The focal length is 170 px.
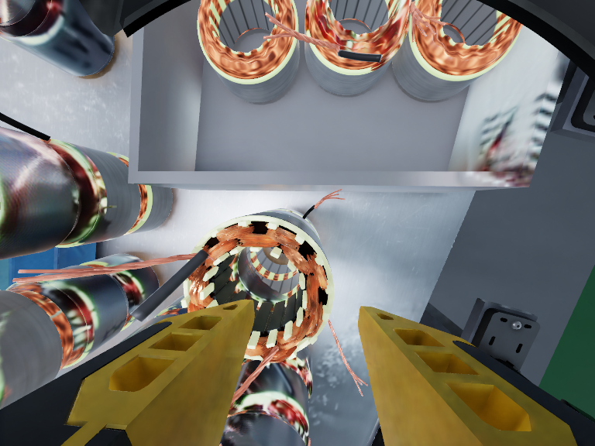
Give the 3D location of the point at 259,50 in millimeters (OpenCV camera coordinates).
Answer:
(-40, -182, 183)

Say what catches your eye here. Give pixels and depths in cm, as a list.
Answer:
- copper wound grey stator (284, 338): 11.8 cm

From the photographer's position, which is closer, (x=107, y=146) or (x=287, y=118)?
(x=287, y=118)

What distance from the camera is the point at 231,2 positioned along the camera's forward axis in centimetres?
19.2

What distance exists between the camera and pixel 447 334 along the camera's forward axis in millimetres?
61

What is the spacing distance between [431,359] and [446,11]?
0.352 meters

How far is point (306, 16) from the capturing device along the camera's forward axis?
0.186m

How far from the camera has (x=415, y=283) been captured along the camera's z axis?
0.911ft

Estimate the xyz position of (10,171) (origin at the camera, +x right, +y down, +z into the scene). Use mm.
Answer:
(-205, -37, 124)

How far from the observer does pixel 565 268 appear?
0.940 metres

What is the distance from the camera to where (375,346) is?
68mm

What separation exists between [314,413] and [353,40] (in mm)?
549

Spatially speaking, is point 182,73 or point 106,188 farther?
point 182,73

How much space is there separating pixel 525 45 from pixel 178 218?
1.530ft

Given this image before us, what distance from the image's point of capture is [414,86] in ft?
0.699

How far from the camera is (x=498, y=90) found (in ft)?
0.624

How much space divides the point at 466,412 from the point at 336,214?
244 millimetres
